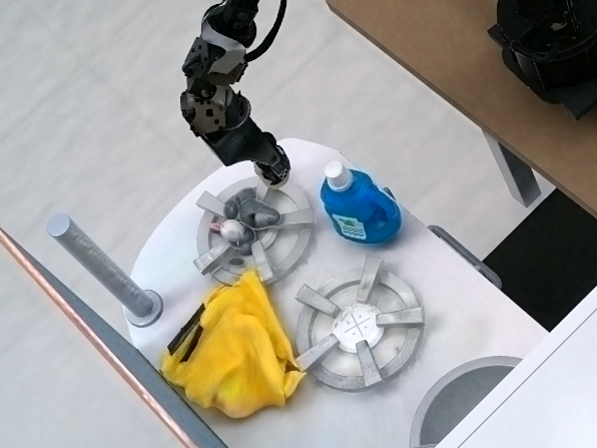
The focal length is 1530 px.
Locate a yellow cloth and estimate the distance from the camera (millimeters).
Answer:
[223,343], 1494 millimeters

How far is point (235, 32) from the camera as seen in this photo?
131.2cm

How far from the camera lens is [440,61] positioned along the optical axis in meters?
1.502

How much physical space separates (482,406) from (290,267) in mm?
548

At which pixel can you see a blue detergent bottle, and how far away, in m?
(361, 209), 1.480 m

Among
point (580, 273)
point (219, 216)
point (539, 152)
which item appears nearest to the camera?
point (539, 152)

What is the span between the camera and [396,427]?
1.451m

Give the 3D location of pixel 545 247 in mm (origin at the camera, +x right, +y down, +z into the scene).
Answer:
(329, 31, 2037)

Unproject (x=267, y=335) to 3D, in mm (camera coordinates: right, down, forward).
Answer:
(-30, 109, 1495)

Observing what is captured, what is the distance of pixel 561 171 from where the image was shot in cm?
140.3

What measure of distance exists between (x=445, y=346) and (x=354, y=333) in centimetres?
9.1

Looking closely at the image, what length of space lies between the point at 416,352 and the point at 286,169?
21.6 centimetres

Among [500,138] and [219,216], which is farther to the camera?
[219,216]

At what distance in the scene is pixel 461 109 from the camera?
1479 mm

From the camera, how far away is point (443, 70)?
4.909 feet

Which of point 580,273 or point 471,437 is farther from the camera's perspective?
point 580,273

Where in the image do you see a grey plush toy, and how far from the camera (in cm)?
[249,206], 156.8 cm

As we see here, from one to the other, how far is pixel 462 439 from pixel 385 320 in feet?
1.498

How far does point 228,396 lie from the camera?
1.494 meters

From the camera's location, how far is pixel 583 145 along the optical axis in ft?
4.619
